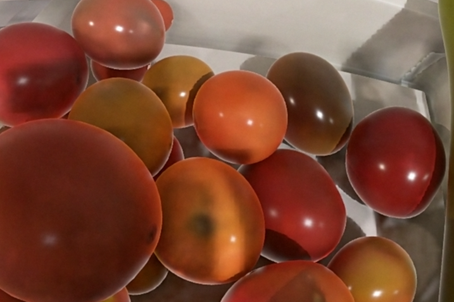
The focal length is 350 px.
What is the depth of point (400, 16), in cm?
30.4
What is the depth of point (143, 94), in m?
0.171
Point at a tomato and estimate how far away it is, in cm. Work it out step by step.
Location: (258, 125)
Edge pixels: (193, 117), (287, 117)
Span in the image = 287 - 193 = 94 px
Physical span ≈ 5.3 cm
Distance = focal length * physical span / span in the image = 350 * 5.3 / 94 = 19.7 cm
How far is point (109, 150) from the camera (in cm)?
11.7
